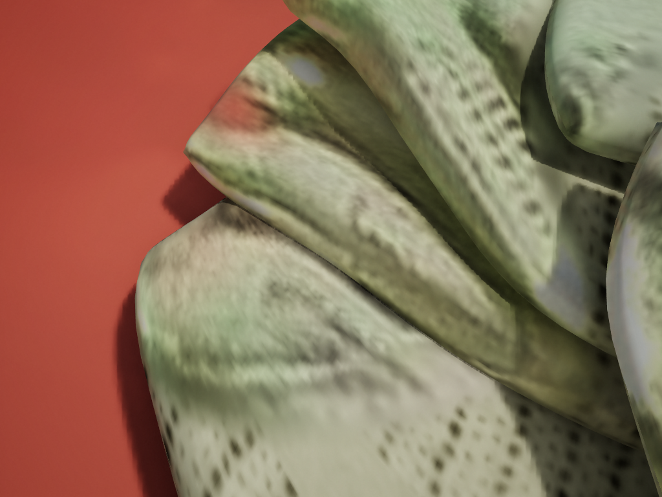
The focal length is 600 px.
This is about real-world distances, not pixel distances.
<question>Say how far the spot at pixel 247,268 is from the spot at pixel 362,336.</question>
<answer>Approx. 1.9 in</answer>
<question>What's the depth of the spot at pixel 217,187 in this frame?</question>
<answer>Approx. 9.8 in</answer>
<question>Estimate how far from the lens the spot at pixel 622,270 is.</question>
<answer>Approx. 6.3 in</answer>
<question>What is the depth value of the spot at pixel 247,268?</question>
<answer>Approx. 8.6 in</answer>
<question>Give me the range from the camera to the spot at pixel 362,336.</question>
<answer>Approx. 8.2 in</answer>
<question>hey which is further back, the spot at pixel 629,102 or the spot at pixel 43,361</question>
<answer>The spot at pixel 43,361</answer>
